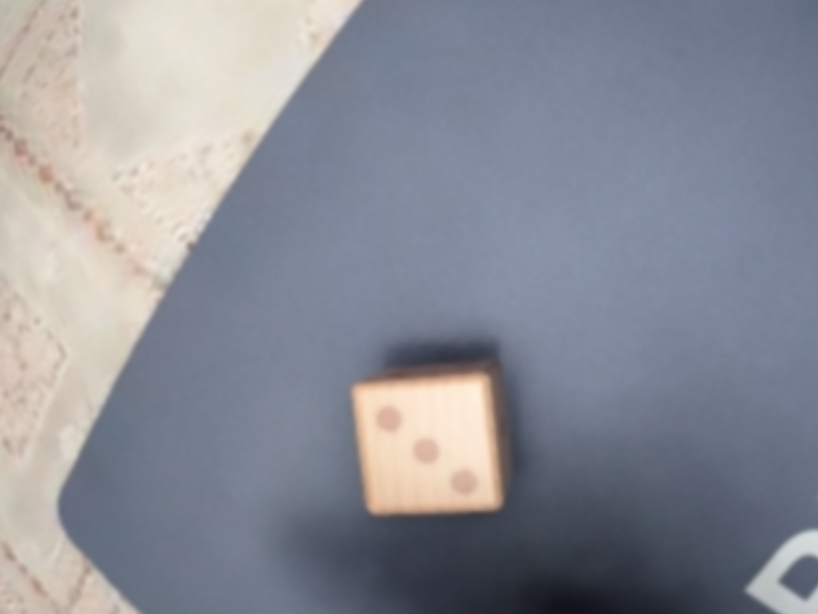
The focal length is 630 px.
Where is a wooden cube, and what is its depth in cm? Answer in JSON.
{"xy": [447, 420], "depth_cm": 12.5}
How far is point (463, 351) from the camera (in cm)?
15.4
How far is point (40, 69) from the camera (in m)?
0.188
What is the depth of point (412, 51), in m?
0.160
